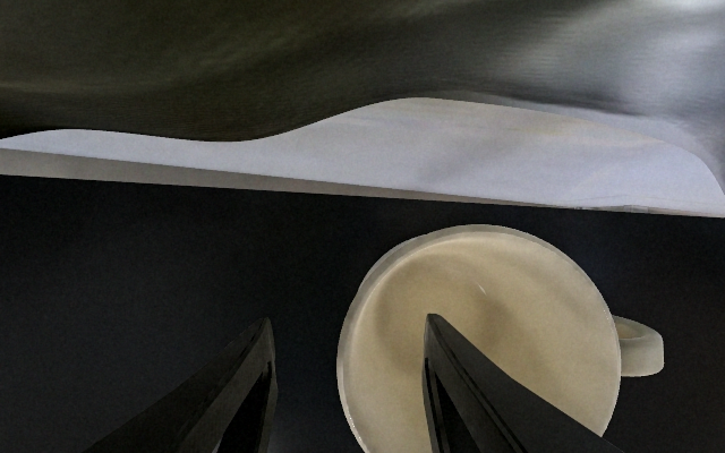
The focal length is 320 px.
The estimated depth of pixel (434, 449) from the camera is 82 millimetres.
Checking pixel (237, 339) against pixel (165, 420), the farther from the camera turns out to be pixel (237, 339).
Pixel (452, 374) lies at roughly 69 millimetres from the camera.
Looking through the camera, pixel (636, 343) is about 106 millimetres away.
The distance between the lens and pixel (244, 342) is 80 millimetres.
